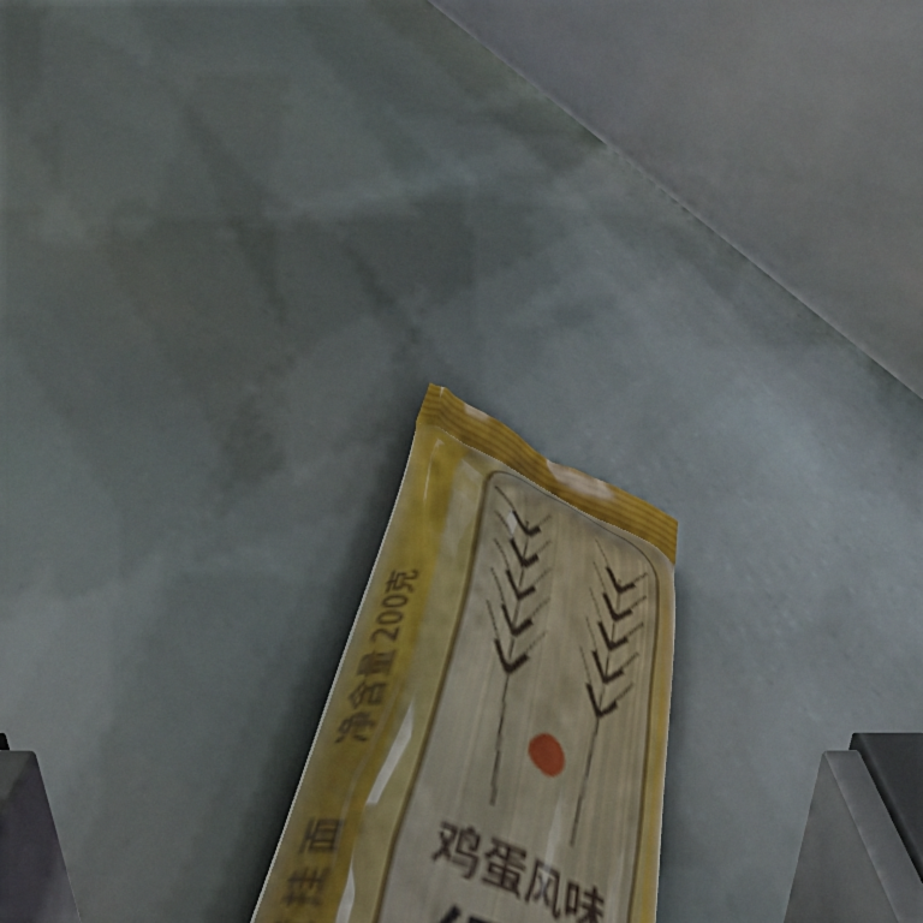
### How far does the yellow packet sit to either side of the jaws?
I'd say 0.008 m to the right.

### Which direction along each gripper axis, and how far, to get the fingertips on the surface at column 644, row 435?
The hand-frame displacement from the fingertips to the surface at column 644, row 435 is 0.060 m to the right, 0.062 m down and 0.212 m forward.

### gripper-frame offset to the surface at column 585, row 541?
Using the gripper's own axes, the move from the fingertips to the surface at column 585, row 541 is 0.033 m to the right, 0.055 m down and 0.141 m forward.

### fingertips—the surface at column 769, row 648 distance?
roughly 0.200 m

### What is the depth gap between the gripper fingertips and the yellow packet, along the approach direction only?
It's 0.095 m.

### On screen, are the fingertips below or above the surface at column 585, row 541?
The fingertips appear below the surface at column 585, row 541 in the frame.

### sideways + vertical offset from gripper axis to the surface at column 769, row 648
Move the gripper 0.087 m to the right and 0.097 m down.

